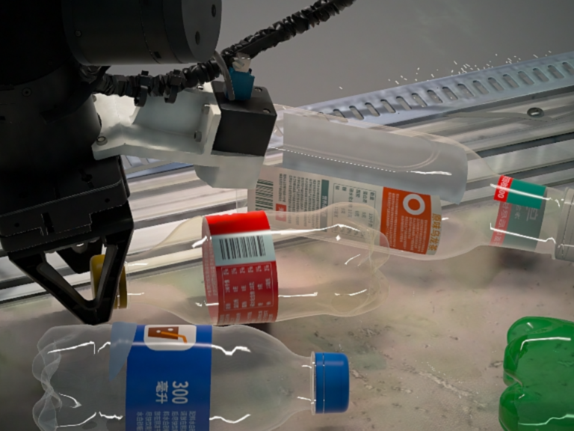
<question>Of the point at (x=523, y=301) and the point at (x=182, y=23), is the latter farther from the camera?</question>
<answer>Nope.</answer>
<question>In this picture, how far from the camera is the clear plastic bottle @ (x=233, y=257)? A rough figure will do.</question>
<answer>Approximately 95 cm.</answer>
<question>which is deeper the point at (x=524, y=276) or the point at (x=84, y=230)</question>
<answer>The point at (x=524, y=276).</answer>
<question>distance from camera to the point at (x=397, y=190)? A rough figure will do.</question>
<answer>Approximately 100 cm.</answer>
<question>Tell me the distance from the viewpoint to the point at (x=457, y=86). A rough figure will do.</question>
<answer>Approximately 119 cm.</answer>
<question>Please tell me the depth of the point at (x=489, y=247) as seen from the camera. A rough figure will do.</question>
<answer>Approximately 105 cm.</answer>
